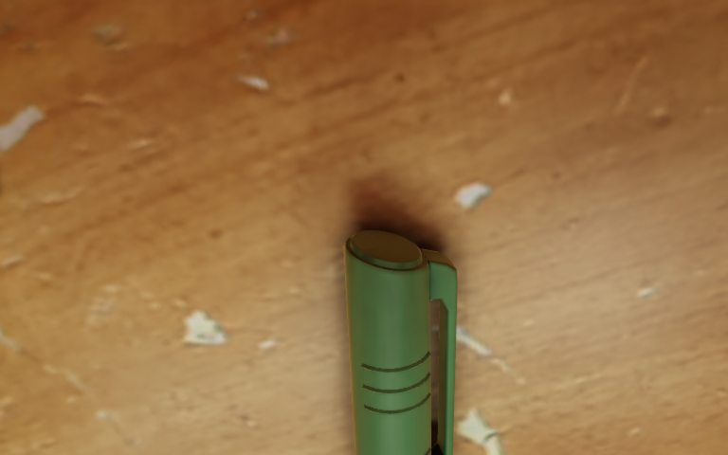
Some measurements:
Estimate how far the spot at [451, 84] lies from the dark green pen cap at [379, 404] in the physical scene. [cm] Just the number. 5.0
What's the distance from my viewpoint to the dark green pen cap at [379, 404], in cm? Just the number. 12.2
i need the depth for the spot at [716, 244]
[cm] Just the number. 12.2
